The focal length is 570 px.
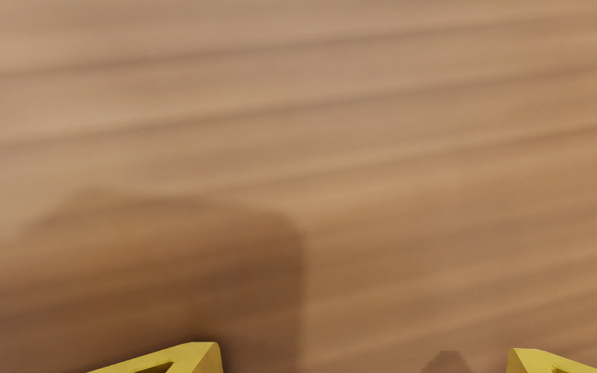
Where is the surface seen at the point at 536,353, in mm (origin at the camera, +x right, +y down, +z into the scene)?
(37, 26, 86)

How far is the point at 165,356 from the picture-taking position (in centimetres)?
8.9

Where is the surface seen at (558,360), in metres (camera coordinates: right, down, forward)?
(0.039, 0.027, 0.083)

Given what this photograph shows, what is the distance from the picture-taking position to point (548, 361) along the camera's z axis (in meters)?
0.082

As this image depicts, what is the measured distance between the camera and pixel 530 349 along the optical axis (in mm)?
87

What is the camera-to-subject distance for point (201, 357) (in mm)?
88

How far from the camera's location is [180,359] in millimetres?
87

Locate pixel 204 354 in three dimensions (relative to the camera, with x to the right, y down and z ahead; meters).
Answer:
(-0.014, 0.026, 0.089)

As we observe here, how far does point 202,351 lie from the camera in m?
0.090

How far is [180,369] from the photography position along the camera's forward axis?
3.30 inches

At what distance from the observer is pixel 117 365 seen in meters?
0.086

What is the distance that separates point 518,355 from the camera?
85mm
